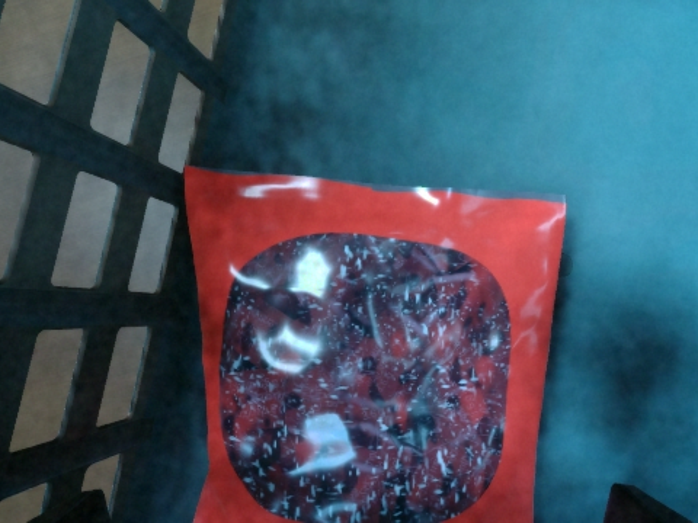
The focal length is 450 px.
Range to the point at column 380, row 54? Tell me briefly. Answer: 157mm.
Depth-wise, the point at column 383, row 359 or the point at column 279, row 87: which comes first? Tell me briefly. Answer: Going with the point at column 383, row 359.
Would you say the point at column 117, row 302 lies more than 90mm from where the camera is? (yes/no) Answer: Yes.
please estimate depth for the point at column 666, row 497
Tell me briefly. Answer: That's 126mm.
